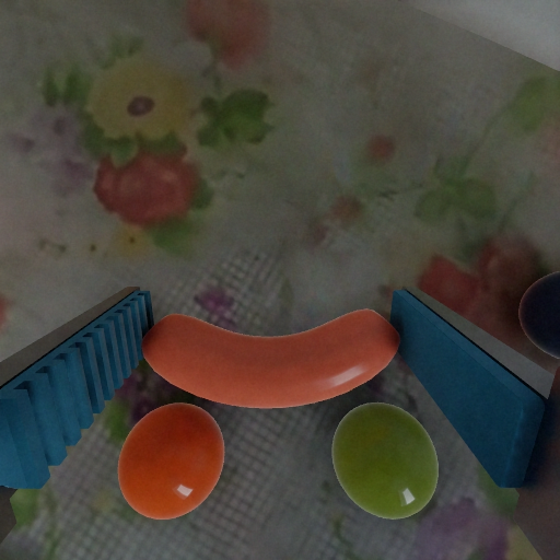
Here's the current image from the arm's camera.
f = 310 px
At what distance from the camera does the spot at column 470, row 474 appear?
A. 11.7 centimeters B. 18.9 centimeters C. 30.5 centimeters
A
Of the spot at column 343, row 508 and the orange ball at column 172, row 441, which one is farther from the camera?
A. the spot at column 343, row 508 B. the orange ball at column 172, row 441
A
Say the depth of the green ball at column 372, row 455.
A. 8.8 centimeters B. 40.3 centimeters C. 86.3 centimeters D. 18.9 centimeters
A
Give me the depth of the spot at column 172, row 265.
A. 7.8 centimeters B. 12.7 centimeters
B
